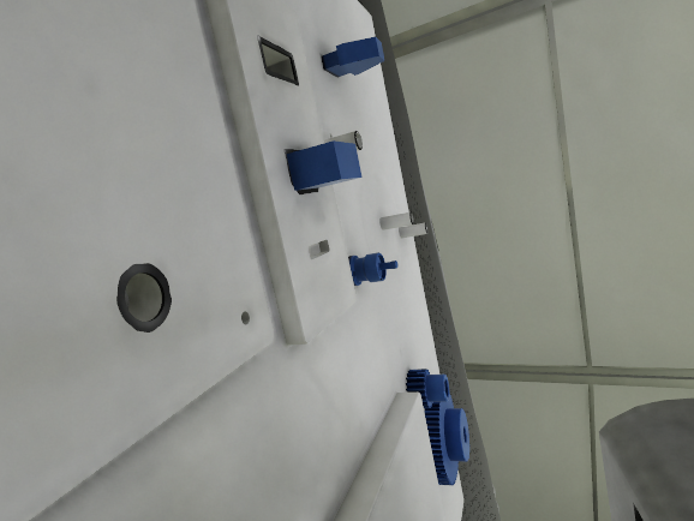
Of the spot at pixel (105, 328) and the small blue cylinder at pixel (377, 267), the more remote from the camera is the small blue cylinder at pixel (377, 267).
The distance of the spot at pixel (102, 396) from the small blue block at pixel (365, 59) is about 18.0 cm.
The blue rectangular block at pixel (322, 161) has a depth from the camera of 13.5 cm.
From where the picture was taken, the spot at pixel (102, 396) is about 6.8 cm away.
